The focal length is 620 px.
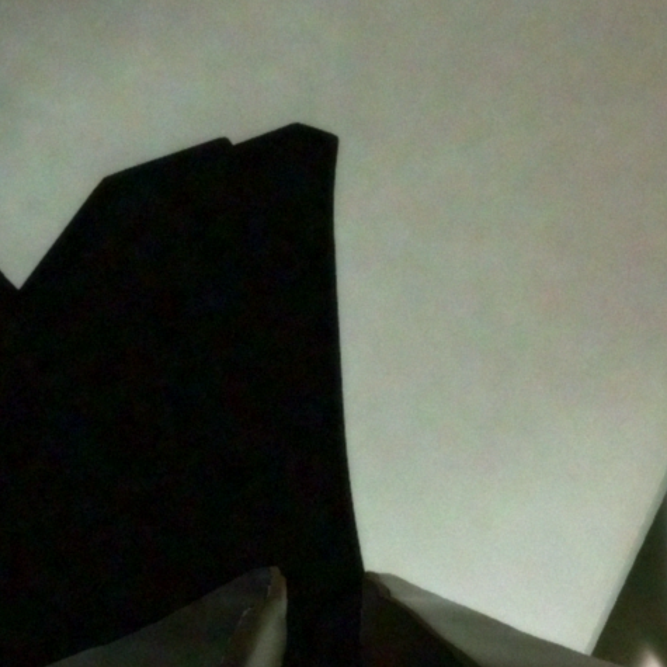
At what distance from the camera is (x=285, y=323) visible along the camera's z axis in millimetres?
128

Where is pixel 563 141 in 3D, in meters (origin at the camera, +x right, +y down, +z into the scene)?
(0.086, -0.069, 0.255)

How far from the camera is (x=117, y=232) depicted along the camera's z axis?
169 millimetres

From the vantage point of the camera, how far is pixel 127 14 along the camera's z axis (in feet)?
0.729

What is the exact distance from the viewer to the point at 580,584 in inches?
14.93

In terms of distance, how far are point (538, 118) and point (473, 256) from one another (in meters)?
0.055

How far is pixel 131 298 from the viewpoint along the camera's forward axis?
0.144 meters

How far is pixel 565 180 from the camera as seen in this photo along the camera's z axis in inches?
10.31

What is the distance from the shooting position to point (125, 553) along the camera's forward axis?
9.0cm

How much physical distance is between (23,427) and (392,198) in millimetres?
178

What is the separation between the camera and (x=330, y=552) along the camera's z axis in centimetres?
8.5

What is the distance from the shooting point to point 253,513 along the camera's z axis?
93 mm

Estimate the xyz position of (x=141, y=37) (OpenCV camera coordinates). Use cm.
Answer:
(-6.7, -9.8, 22.5)

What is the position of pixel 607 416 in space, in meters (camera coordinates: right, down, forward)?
(0.138, 0.046, 0.318)
